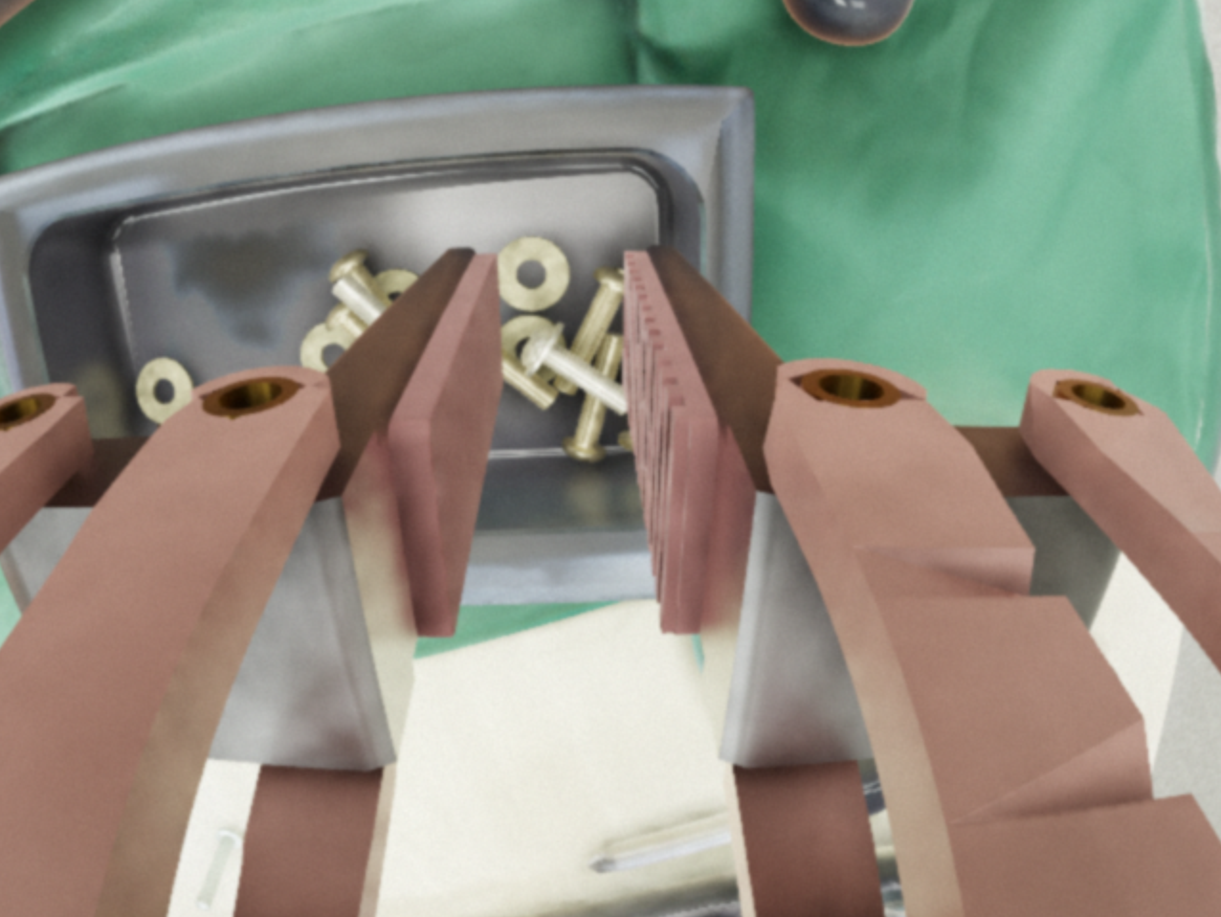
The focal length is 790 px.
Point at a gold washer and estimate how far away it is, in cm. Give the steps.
Location: (538, 301)
Opposite edges: (531, 235), (537, 309)
Size in pixels = √((537 - 531)² + (309 - 235)²) = 74 px
Actual size ≈ 1.7 cm
Distance from the camera = focal length × actual size / size in pixels = 790 × 1.7 / 74 = 18.1 cm
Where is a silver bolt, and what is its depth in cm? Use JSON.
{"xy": [575, 372], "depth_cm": 17.6}
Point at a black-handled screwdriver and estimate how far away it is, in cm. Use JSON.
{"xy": [714, 829], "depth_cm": 25.3}
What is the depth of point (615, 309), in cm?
17.5
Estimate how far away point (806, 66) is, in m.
0.16
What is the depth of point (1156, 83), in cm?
15.0
